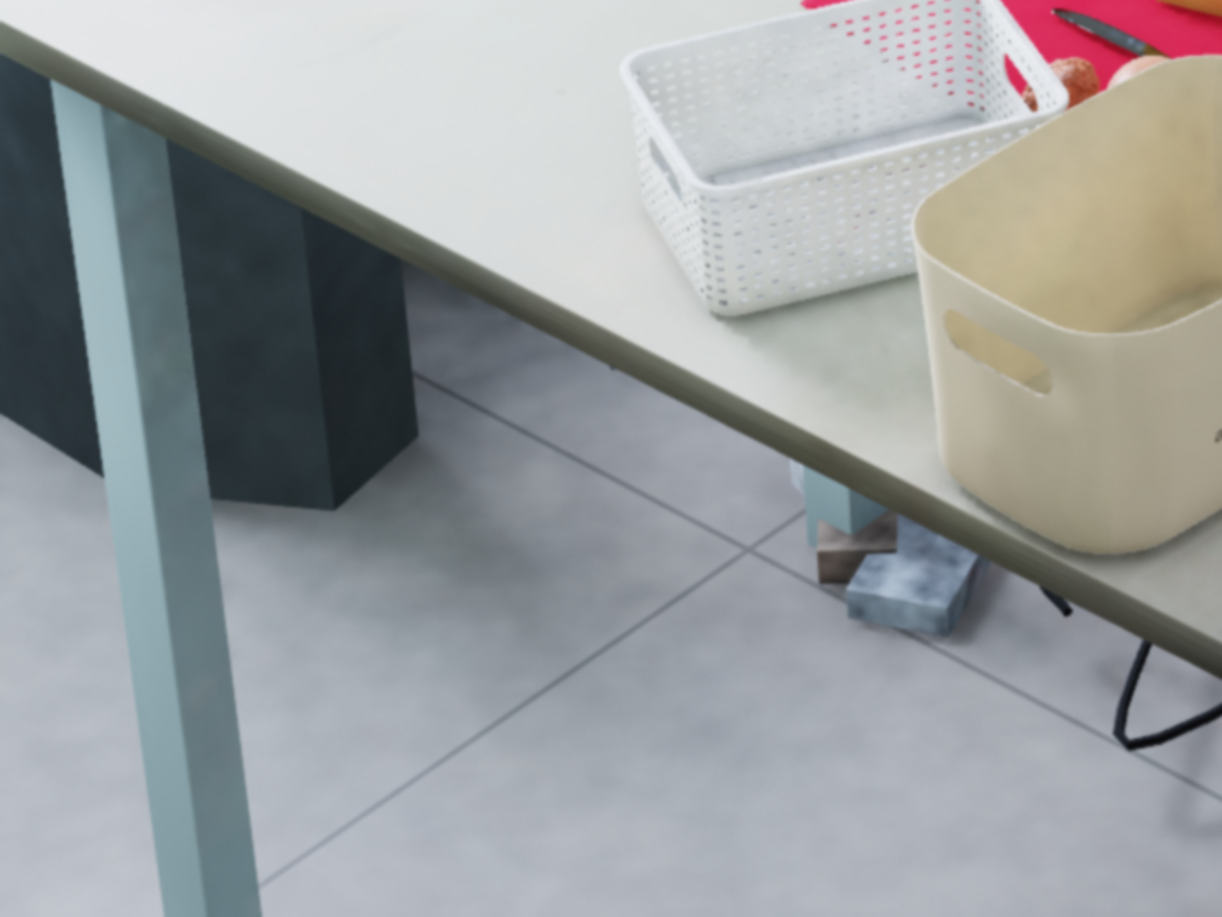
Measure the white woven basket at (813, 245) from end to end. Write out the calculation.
Actual size ≈ 23.9 cm
Endpoints: (642, 193), (1069, 93)
Apparent size = √((1069 - 642)² + (193 - 93)²) = 439 px
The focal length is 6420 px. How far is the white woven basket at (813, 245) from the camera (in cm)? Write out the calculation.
Distance = focal length × actual size / apparent size = 6420 × 23.9 / 439 = 349.5 cm
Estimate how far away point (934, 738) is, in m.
4.313
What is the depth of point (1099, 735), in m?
4.312
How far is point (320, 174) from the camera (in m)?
3.551
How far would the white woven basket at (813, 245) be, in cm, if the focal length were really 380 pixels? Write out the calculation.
Distance = focal length × actual size / apparent size = 380 × 23.9 / 439 = 20.7 cm
